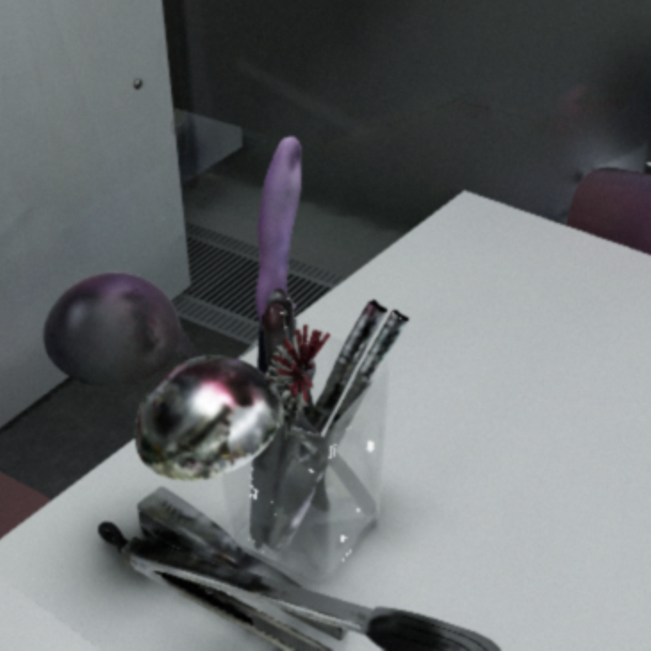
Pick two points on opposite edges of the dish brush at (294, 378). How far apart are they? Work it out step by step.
Physical size ≈ 7.4 cm
Opposite edges: (288, 438), (300, 329)
Size in pixels = sqrt((300 - 288)^2 + (438 - 329)^2) = 110 px
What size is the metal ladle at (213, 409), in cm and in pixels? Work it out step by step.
Physical size ≈ 8.4 cm
Opposite edges: (153, 470), (256, 367)
Size in pixels = sqrt((256 - 153)^2 + (470 - 367)^2) = 146 px
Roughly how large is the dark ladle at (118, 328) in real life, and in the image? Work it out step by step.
Physical size ≈ 8.5 cm
Opposite edges: (52, 362), (171, 302)
Size in pixels = sqrt((171 - 52)^2 + (362 - 302)^2) = 133 px
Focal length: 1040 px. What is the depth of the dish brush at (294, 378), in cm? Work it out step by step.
Depth = focal length * physical size / size in pixels = 1040 * 7.4 / 110 = 70.0 cm
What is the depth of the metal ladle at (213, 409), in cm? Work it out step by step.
Depth = focal length * physical size / size in pixels = 1040 * 8.4 / 146 = 59.8 cm
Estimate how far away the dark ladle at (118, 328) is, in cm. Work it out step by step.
Depth = focal length * physical size / size in pixels = 1040 * 8.5 / 133 = 66.5 cm
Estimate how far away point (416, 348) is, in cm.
106.1
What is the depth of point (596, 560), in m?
0.837
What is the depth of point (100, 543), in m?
0.845
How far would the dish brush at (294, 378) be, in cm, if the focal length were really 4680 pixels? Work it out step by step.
Depth = focal length * physical size / size in pixels = 4680 * 7.4 / 110 = 314.8 cm
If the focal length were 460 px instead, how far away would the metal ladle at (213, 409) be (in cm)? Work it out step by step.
Depth = focal length * physical size / size in pixels = 460 * 8.4 / 146 = 26.5 cm
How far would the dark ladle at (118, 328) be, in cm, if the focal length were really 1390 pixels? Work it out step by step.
Depth = focal length * physical size / size in pixels = 1390 * 8.5 / 133 = 88.8 cm
